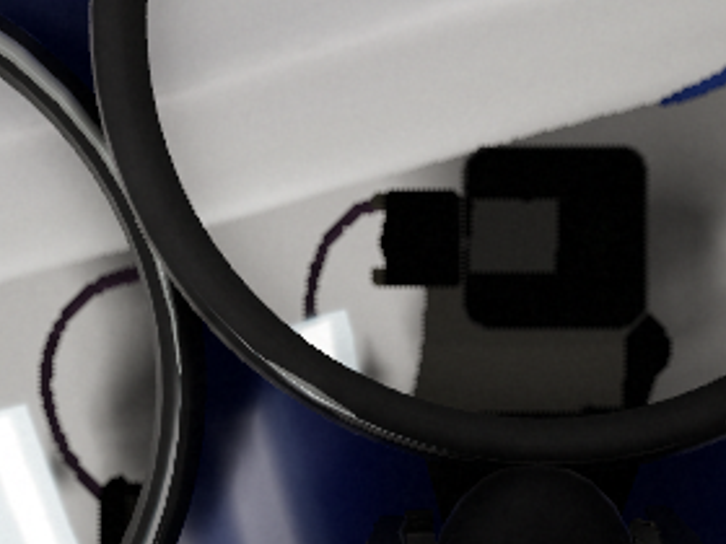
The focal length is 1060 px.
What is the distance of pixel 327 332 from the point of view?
0.095m

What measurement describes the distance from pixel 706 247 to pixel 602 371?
0.014m

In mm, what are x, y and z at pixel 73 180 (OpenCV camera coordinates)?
(-27, -9, 100)

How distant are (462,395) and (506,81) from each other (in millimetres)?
28

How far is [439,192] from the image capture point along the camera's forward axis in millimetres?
93

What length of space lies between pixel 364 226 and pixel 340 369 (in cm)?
1.3

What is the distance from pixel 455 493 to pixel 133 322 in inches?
1.34

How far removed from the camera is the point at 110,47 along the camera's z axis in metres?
0.094

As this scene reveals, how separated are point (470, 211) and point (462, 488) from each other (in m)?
0.026

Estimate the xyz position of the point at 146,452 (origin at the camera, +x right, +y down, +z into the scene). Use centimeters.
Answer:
(-2.0, 1.7, 10.2)

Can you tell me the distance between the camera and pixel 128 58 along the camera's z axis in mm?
94

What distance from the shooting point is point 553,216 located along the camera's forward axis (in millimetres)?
92

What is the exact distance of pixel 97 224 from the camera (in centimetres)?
10.0

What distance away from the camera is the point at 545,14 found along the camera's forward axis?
91 mm

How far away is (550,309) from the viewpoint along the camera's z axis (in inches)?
3.66

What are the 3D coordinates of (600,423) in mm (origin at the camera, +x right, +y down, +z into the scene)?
(21, 13, 93)

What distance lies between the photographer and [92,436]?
0.101 metres
